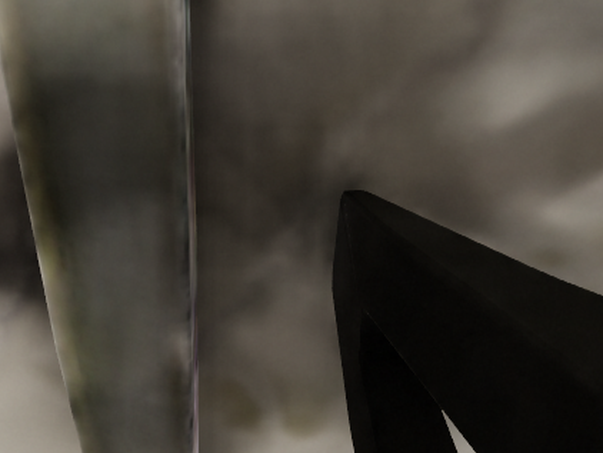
What is the direct line distance between the spot at pixel (x=15, y=162) and the spot at pixel (x=139, y=306)? [inches]

0.9 inches.

What is the direct line distance between the spot at pixel (x=359, y=303) and the spot at pixel (x=100, y=437)? [inches]

1.3 inches.

What is the direct line distance between the spot at pixel (x=15, y=230) and the spot at pixel (x=87, y=343)? [inches]

0.8 inches.

Estimate the camera's range to the spot at pixel (x=87, y=343). [inches]

2.5 inches.

depth of the spot at pixel (x=15, y=162)
[inches]

2.7 inches.

Checking: how far is the spot at pixel (x=569, y=7) from my camera right now? [inches]

2.6 inches.

What's the distance to the spot at pixel (x=139, y=306) from the camera position? [inches]

2.4 inches.

